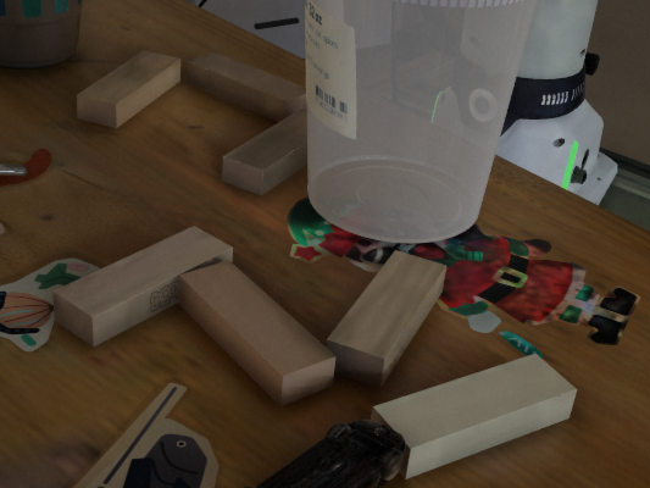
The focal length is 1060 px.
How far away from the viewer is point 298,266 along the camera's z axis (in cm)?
47.6

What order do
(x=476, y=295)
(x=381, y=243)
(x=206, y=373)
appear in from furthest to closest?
(x=381, y=243) > (x=476, y=295) > (x=206, y=373)

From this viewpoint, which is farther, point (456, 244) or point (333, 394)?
point (456, 244)

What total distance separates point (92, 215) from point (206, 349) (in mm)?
114

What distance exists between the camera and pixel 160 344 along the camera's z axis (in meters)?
0.419

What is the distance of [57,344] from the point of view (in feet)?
1.355

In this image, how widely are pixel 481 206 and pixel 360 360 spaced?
0.531 ft

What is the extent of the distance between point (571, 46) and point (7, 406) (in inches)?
25.47

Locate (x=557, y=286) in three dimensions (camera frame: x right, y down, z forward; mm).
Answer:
(106, 19, 481)

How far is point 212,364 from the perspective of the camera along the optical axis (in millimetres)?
411

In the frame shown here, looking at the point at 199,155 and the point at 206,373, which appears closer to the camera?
the point at 206,373

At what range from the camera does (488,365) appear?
0.426 m

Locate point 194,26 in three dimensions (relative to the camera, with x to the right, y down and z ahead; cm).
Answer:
(-8.8, -14.7, 71.7)

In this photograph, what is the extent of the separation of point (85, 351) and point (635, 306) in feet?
0.785

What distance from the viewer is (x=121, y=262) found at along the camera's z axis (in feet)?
1.439

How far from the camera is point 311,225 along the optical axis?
508mm

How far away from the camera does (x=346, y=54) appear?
0.450m
